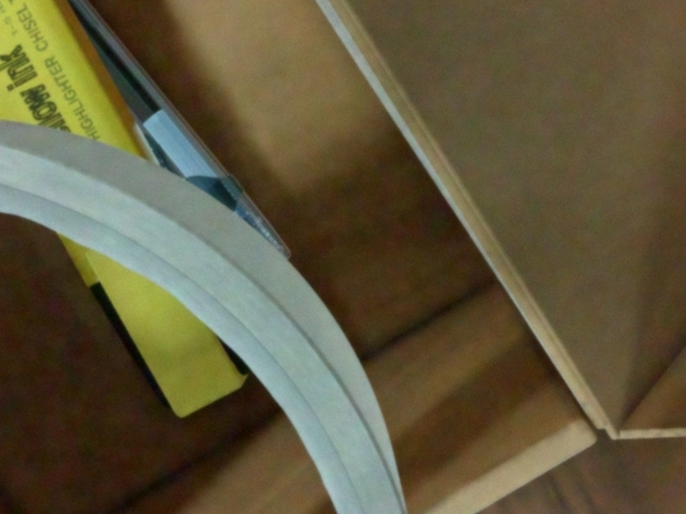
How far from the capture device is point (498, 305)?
8.99 inches

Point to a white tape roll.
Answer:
[109,196]

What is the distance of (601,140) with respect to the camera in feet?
0.539

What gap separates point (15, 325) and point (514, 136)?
0.475ft

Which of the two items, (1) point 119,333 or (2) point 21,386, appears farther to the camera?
(2) point 21,386

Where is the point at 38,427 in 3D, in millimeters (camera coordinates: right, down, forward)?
(-73, 41, 255)

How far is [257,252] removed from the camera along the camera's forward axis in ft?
0.314

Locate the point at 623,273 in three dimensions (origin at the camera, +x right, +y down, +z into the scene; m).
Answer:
(0.043, 0.002, 0.160)

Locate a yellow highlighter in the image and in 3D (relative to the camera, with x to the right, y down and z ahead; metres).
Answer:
(25, 15), at (-0.064, -0.049, 0.213)

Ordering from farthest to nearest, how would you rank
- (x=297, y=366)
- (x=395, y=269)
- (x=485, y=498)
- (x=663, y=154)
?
(x=395, y=269), (x=663, y=154), (x=485, y=498), (x=297, y=366)

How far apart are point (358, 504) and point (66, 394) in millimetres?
181

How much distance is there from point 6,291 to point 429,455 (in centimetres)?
12.3

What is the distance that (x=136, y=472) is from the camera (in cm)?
25.6

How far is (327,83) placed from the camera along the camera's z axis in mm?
239

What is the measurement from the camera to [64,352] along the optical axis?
0.252 m

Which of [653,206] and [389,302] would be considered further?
[389,302]

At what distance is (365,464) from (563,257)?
0.077 m

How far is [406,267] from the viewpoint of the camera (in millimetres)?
246

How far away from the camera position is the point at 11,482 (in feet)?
0.845
